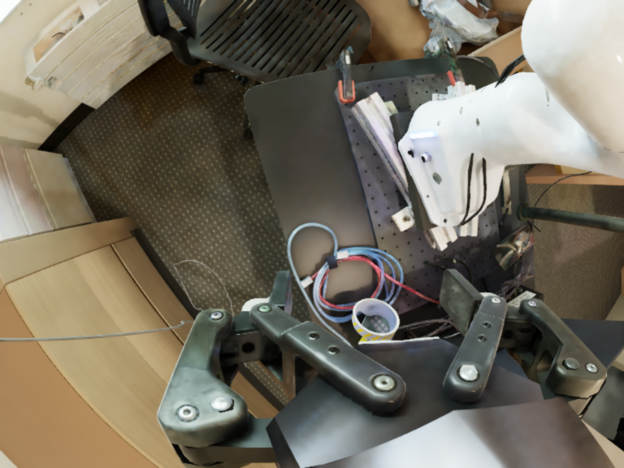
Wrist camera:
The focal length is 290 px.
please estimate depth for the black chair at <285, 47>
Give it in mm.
725 mm
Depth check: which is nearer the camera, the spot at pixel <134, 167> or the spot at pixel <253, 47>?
the spot at pixel <253, 47>
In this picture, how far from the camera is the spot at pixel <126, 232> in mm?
1008 mm
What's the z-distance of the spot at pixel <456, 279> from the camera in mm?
137 mm
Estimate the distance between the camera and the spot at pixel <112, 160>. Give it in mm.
1083 mm
